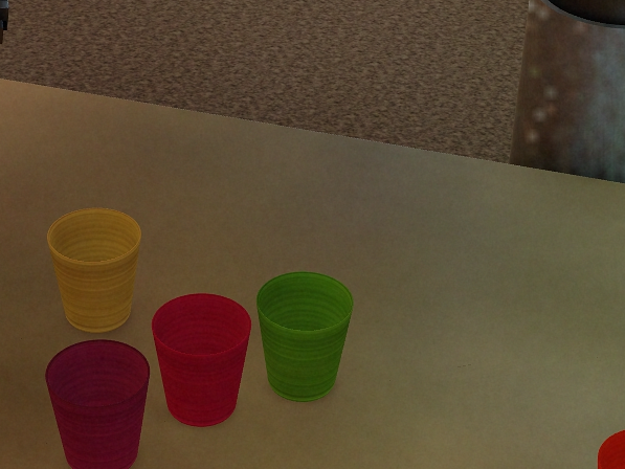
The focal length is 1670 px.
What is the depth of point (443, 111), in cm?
310.6
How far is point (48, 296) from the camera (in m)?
1.418
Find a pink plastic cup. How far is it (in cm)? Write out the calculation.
Pixel: (205, 340)
Edges: (201, 293), (201, 426)
Span in the image = 426 - 293 = 133 px
Real span: about 10.3 cm
Depth = focal length * real span / span in the image = 1670 * 10.3 / 133 = 129.3 cm
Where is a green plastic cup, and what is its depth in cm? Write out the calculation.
Pixel: (316, 336)
Edges: (282, 396), (311, 272)
Span in the image = sqrt((311 - 282)^2 + (396 - 272)^2) = 127 px
Real span: about 10.1 cm
Depth = focal length * real span / span in the image = 1670 * 10.1 / 127 = 132.8 cm
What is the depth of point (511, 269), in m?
1.479
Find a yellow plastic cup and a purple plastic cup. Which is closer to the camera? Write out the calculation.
Yellow plastic cup: pixel (97, 244), depth: about 140.0 cm
Purple plastic cup: pixel (106, 421), depth: about 119.8 cm
Depths: 119.8 < 140.0
Closer: purple plastic cup
